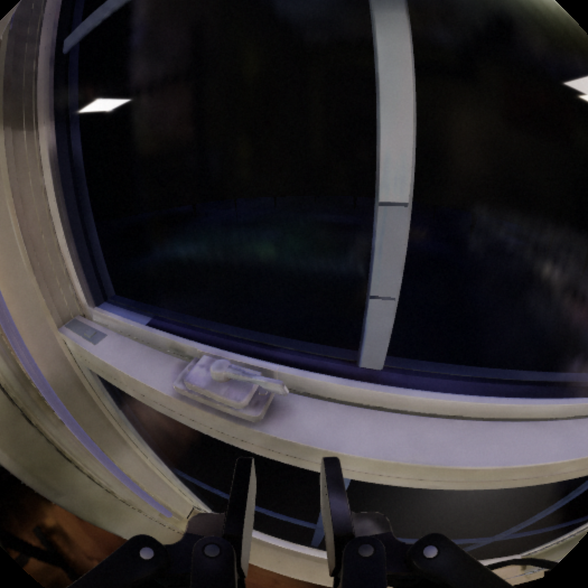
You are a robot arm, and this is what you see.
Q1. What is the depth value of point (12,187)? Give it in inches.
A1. Somewhere near 5.0 inches.

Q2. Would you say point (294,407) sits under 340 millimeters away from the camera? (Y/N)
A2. Y

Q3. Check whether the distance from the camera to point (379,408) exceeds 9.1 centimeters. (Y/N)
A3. Y

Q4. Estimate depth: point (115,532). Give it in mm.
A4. Estimated at 397 millimeters.

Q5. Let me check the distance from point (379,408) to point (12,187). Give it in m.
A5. Roughly 0.334 meters in a straight line.

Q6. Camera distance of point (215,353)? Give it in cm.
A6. Depth: 16.7 centimeters.

